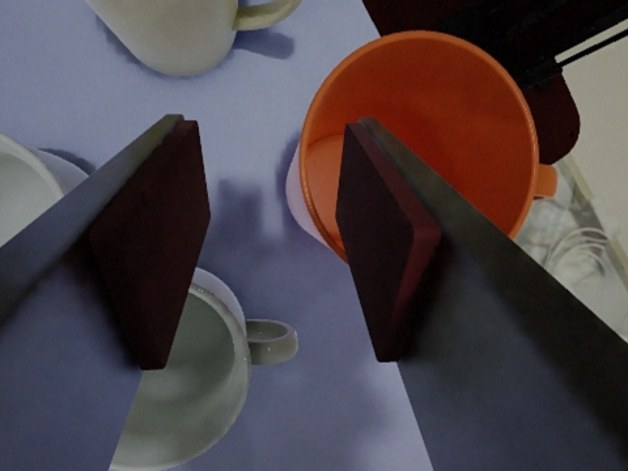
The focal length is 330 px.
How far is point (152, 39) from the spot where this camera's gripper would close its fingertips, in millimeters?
119

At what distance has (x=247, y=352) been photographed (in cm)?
13.9

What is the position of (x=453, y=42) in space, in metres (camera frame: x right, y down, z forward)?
(0.044, -0.061, 0.107)

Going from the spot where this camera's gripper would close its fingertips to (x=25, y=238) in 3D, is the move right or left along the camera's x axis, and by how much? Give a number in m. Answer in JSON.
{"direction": "left", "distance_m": 0.017}

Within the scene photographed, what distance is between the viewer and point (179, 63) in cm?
17.0

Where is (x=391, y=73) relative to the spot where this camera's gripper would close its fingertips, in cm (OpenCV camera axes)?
(3.9, -4.8, 5.3)

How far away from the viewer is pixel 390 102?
0.500 feet

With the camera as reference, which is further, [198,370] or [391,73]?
[198,370]

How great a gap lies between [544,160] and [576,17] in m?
0.28

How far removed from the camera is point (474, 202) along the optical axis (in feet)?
0.46

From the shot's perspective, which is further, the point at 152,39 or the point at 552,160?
the point at 552,160

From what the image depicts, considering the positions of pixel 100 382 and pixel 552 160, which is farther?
pixel 552 160

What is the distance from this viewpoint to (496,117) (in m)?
0.12

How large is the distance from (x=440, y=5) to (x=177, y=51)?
26.68 inches

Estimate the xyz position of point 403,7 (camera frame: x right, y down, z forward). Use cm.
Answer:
(16.9, -43.2, 63.2)

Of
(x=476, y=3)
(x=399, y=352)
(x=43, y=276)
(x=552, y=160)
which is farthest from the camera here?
(x=552, y=160)

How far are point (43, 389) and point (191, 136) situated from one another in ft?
0.15

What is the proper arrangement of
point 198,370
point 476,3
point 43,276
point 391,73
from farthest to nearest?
1. point 476,3
2. point 198,370
3. point 391,73
4. point 43,276

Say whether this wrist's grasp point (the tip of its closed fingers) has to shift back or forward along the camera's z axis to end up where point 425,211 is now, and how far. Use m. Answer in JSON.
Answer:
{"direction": "back", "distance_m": 0.035}

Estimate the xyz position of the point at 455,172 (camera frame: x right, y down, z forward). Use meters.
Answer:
(0.064, -0.029, 0.152)

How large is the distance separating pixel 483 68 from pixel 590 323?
4.46 inches

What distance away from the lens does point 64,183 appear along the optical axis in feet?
0.44

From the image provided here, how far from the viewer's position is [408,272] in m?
0.04

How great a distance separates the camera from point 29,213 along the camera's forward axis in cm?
17.2

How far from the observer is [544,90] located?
2.299 ft

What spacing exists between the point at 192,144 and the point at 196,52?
13.3 cm
